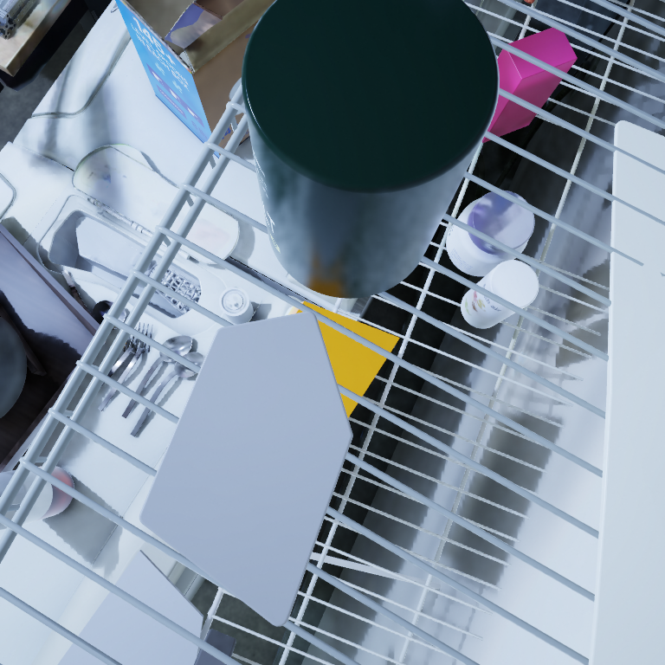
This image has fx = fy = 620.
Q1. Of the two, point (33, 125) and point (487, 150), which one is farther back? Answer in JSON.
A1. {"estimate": "point (487, 150)"}

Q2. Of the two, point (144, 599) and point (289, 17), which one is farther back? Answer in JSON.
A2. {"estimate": "point (144, 599)"}

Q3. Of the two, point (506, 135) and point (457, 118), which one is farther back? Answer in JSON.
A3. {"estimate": "point (506, 135)"}

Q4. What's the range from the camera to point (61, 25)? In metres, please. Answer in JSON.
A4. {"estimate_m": 1.327}

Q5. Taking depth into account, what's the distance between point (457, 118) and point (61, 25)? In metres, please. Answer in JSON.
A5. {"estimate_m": 1.427}

